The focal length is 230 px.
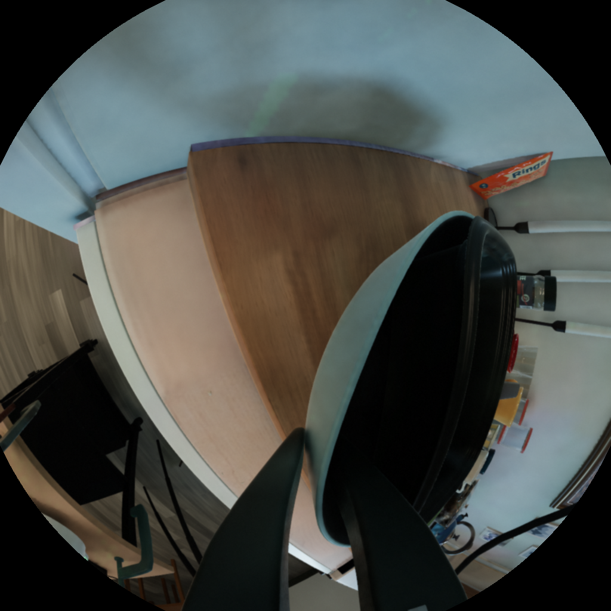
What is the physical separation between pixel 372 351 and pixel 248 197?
0.127 m

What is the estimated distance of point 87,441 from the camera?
0.367 meters

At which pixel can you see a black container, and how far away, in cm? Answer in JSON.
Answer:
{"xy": [457, 308], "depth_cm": 7.8}

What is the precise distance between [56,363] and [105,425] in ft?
1.063

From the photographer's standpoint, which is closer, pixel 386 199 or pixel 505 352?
pixel 505 352

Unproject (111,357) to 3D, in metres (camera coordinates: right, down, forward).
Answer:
(-0.862, 0.232, 0.755)

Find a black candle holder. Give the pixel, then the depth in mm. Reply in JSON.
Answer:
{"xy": [490, 216], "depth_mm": 396}

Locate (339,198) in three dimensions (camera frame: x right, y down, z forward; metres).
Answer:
(0.029, -0.090, 0.181)

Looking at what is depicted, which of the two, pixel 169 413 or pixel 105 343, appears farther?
pixel 105 343

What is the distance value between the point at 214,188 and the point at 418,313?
0.141 meters

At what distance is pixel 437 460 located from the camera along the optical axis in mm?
75

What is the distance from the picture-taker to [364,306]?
3.24 inches

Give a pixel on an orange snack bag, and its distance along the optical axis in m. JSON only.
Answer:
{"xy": [496, 185], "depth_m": 0.310}

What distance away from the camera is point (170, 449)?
0.894 meters

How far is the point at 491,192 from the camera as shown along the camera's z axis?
34.4 cm

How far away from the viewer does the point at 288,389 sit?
16.9cm

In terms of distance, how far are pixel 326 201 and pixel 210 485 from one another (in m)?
0.292

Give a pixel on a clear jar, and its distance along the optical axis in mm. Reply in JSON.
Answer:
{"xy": [514, 438], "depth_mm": 409}

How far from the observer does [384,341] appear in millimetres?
134

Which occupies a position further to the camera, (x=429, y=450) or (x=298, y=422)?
(x=298, y=422)

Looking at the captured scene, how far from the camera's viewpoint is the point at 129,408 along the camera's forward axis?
79.3cm
